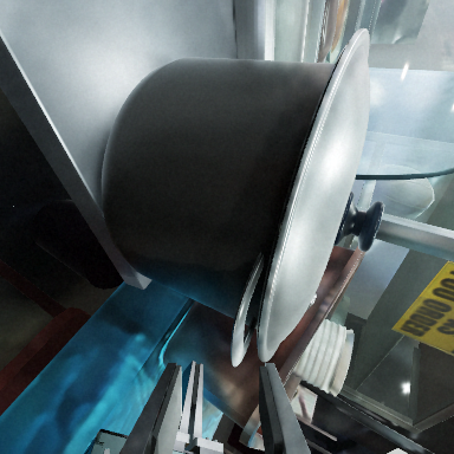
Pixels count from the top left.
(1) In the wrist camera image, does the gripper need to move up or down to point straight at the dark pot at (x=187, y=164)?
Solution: up
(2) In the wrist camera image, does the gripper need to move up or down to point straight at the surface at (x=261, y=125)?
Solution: up
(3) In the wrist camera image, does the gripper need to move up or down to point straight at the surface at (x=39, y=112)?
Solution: up
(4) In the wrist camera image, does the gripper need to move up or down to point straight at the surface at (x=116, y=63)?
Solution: up
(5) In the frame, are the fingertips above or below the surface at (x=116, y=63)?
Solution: below
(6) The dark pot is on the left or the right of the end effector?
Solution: left
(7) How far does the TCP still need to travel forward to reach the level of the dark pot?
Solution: around 3.3 inches
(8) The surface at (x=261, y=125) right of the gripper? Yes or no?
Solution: yes
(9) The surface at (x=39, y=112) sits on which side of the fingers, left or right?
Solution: left
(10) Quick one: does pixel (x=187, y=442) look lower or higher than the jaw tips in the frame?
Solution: lower
